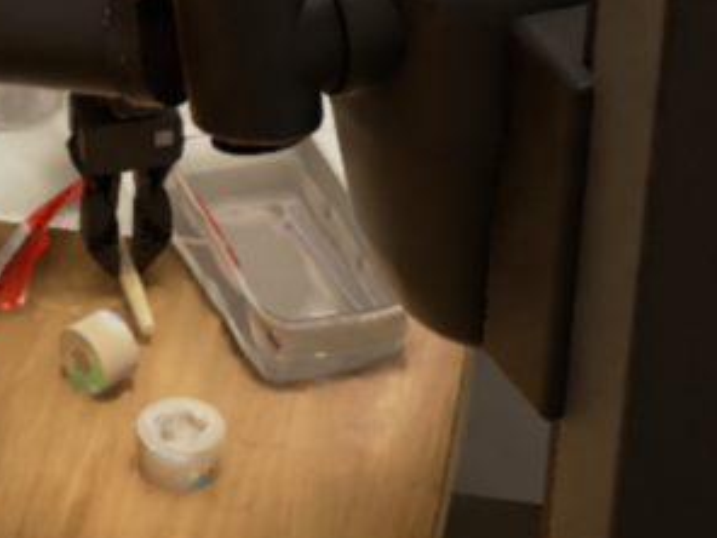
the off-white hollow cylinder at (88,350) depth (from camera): 299 cm
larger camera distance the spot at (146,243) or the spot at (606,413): the spot at (146,243)
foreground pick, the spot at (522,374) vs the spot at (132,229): the spot at (522,374)
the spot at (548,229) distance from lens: 249 cm
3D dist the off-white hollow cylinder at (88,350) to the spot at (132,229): 15 cm
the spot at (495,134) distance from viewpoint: 251 cm
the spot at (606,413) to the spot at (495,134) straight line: 19 cm
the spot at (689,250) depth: 243 cm
